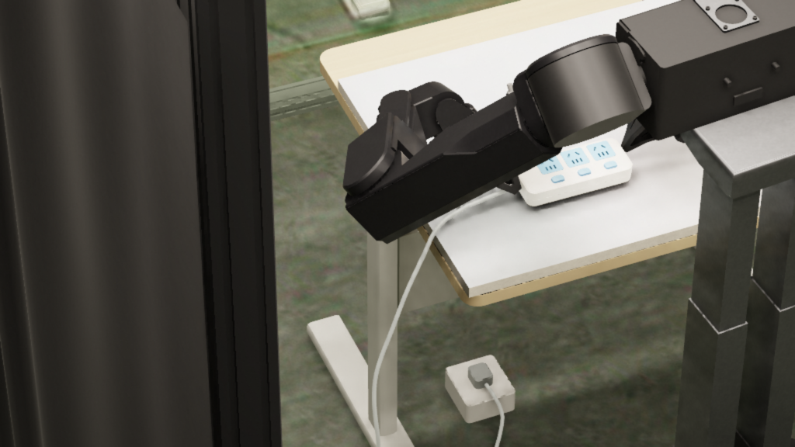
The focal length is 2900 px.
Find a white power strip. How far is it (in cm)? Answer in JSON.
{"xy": [569, 166], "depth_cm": 418.0}
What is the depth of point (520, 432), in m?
4.835
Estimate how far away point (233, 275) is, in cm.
250.5
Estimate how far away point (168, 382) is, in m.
2.621
